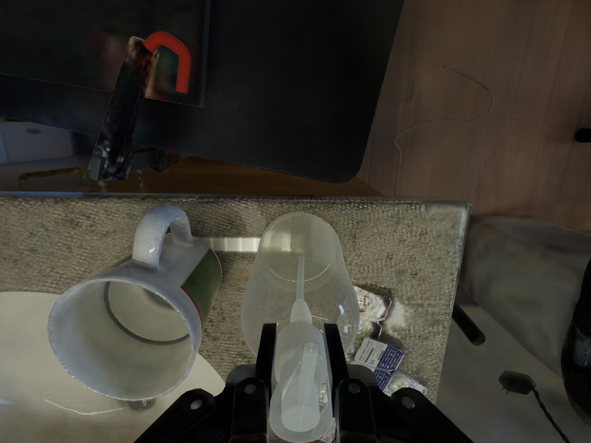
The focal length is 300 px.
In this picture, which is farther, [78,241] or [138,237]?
[78,241]

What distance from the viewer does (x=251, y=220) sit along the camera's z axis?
0.28 metres

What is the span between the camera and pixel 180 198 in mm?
277

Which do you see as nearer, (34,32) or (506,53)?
(34,32)

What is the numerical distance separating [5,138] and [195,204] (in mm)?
811

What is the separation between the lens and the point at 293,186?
0.48m

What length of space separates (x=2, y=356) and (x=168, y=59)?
1.713 ft

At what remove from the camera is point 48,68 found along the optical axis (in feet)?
0.77

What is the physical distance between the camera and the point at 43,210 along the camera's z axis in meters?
0.28

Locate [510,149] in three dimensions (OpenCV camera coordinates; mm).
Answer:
(808, -270, 1129)

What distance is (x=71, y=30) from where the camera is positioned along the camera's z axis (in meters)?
0.23

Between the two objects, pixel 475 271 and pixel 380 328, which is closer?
pixel 380 328

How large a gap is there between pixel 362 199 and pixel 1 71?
31.0 cm

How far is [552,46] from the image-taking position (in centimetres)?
103.1

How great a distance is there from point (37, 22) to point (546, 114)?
1.43 metres

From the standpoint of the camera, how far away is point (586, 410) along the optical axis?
65.2 centimetres

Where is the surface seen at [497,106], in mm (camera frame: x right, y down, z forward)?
(729, -415, 1086)
